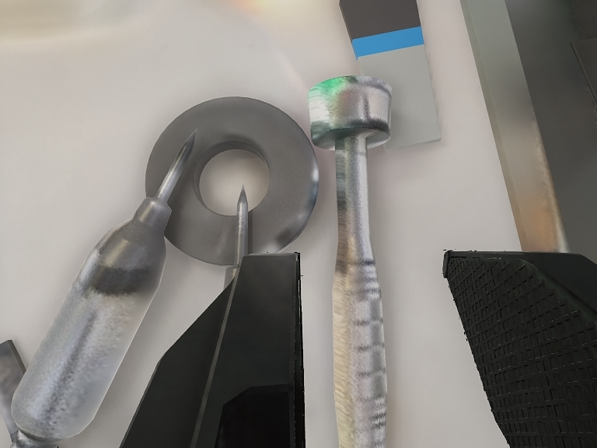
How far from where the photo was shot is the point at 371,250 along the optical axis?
4.42 inches

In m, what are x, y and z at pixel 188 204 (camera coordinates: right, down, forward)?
(-0.031, -0.006, 0.120)

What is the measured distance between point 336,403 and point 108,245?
2.74 inches

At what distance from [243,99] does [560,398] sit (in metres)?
0.105

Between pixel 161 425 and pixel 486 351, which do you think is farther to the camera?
pixel 486 351

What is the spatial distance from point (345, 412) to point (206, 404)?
84 mm

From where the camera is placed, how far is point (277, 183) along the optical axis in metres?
0.121

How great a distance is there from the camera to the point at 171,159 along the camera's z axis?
0.403 ft

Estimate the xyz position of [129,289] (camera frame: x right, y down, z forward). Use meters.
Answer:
(-0.041, 0.016, 0.105)

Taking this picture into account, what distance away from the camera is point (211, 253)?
0.387 feet

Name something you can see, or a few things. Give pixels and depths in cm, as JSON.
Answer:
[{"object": "long silver screwdriver", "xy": [357, 117], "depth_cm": 10.8}]

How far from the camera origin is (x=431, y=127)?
0.127m

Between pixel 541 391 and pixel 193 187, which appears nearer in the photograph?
pixel 541 391

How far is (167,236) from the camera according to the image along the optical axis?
11.9 cm

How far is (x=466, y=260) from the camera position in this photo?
7.6 centimetres

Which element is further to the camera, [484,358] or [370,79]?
[370,79]

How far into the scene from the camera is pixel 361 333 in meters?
0.107
